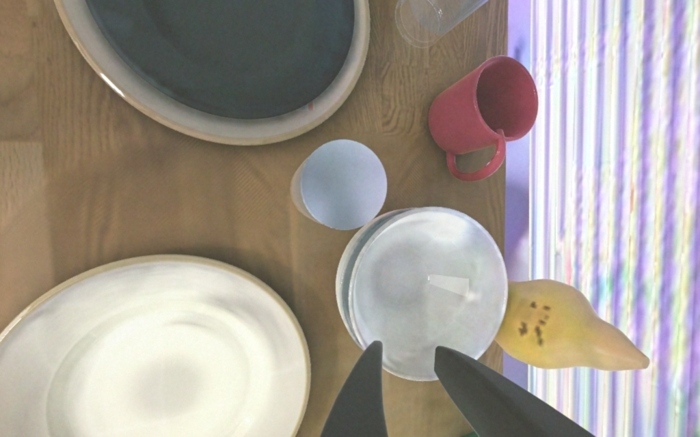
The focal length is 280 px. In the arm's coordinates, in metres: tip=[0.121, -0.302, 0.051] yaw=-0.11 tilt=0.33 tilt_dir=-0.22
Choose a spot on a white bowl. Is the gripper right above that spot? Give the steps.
White bowl: at (443, 290)
Spot straight below the gripper: (350, 295)
Offset right in the picture ≈ 0.123 m
Offset up in the picture ≈ -0.012 m
Picture right, in the arm's axes = (cos(yaw), sin(yaw)) = (cos(-0.11), sin(-0.11)) = (0.994, -0.110)
Picture up, in the arm's axes = (-sin(yaw), cos(yaw)) = (0.110, 0.994)
Move = offset right · picture right + offset up · picture up = 0.123 · (0.994, -0.110) + (-0.012) · (0.110, 0.994) = (0.121, -0.025) m
New position = tip + move = (0.121, -0.302) + (0.121, -0.025) = (0.242, -0.327) m
Distance to move = √(0.121² + (-0.025)²) = 0.124 m
Lined up (within 0.02 m)? 0.124 ≥ 0.02, so no
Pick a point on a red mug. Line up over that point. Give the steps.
Red mug: at (497, 108)
Spot straight below the gripper: (350, 295)
Offset right in the picture ≈ 0.185 m
Offset up in the picture ≈ 0.201 m
Picture right, in the arm's axes = (cos(yaw), sin(yaw)) = (cos(-0.11), sin(-0.11)) = (0.994, -0.110)
Picture up, in the arm's axes = (-sin(yaw), cos(yaw)) = (0.110, 0.994)
Move = offset right · picture right + offset up · picture up = 0.185 · (0.994, -0.110) + 0.201 · (0.110, 0.994) = (0.206, 0.179) m
New position = tip + move = (0.121, -0.302) + (0.206, 0.179) = (0.327, -0.123) m
Distance to move = √(0.206² + 0.179²) = 0.273 m
Already lined up (within 0.02 m)? 0.273 ≥ 0.02, so no
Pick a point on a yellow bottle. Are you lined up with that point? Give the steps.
Yellow bottle: at (564, 339)
Spot straight below the gripper: (350, 295)
Offset right in the picture ≈ 0.159 m
Offset up in the picture ≈ -0.021 m
Picture right, in the arm's axes = (cos(yaw), sin(yaw)) = (cos(-0.11), sin(-0.11)) = (0.994, -0.110)
Picture up, in the arm's axes = (-sin(yaw), cos(yaw)) = (0.110, 0.994)
Move = offset right · picture right + offset up · picture up = 0.159 · (0.994, -0.110) + (-0.021) · (0.110, 0.994) = (0.156, -0.038) m
New position = tip + move = (0.121, -0.302) + (0.156, -0.038) = (0.277, -0.340) m
Distance to move = √(0.156² + (-0.038)²) = 0.161 m
Lined up (within 0.02 m)? 0.161 ≥ 0.02, so no
